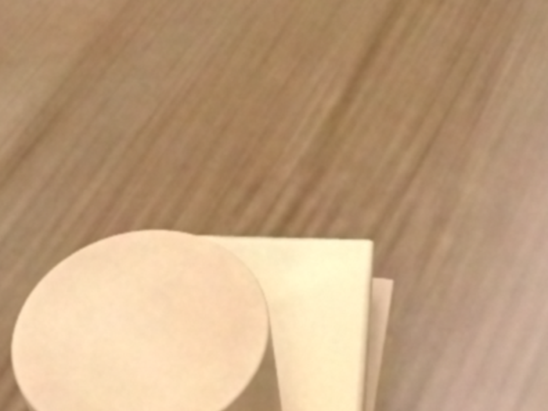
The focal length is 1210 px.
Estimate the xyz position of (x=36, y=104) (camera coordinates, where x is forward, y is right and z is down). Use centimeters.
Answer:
(28.4, -5.5, -2.3)

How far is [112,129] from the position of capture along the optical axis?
0.910ft

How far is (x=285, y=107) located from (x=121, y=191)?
0.140 feet

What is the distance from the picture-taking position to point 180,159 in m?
0.270

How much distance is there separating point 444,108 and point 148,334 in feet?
0.494

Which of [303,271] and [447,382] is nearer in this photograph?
[303,271]

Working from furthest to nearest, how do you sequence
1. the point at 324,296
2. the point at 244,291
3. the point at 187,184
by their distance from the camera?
the point at 187,184 > the point at 324,296 > the point at 244,291

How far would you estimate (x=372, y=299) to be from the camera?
0.631 ft

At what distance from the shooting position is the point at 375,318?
0.624 ft

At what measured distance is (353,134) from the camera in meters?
0.271

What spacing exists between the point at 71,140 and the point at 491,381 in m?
0.110

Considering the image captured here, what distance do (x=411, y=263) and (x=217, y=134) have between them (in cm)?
5.6

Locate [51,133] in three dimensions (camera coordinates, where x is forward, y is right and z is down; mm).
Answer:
(278, -50, -16)

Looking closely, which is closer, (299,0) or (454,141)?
(454,141)

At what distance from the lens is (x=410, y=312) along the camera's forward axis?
0.241 meters

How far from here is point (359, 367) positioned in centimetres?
16.8

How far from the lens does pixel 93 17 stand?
0.301 m
